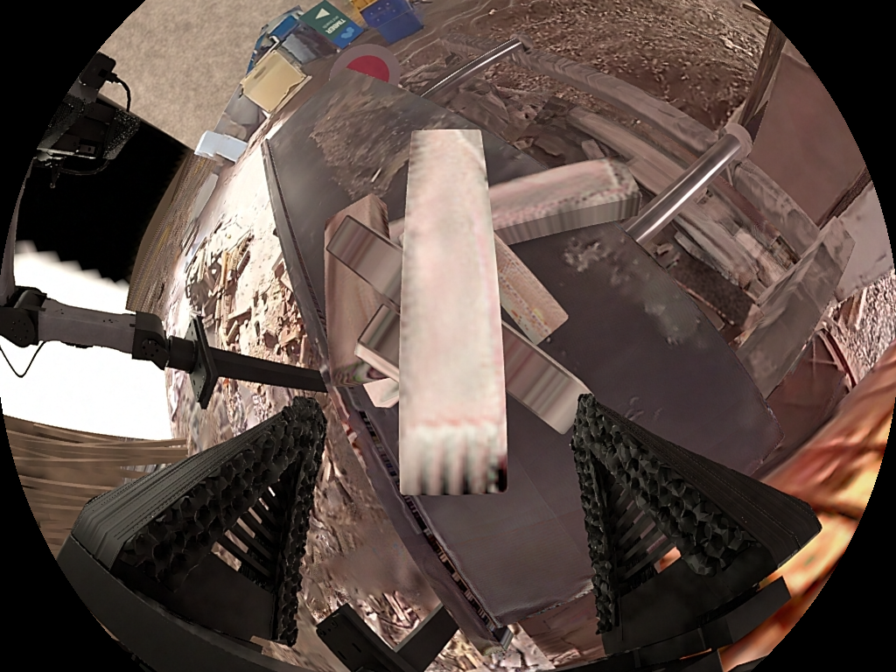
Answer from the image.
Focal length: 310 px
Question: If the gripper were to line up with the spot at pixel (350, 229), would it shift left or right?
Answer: left

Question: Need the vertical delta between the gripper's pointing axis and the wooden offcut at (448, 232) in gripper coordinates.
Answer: up 37 mm

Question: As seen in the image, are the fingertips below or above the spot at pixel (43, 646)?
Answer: above

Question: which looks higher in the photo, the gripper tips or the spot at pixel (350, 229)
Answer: the spot at pixel (350, 229)

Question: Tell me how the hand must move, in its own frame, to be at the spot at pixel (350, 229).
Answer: left 67 mm, up 34 mm, forward 136 mm

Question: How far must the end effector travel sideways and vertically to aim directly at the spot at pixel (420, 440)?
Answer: left 12 mm, down 40 mm

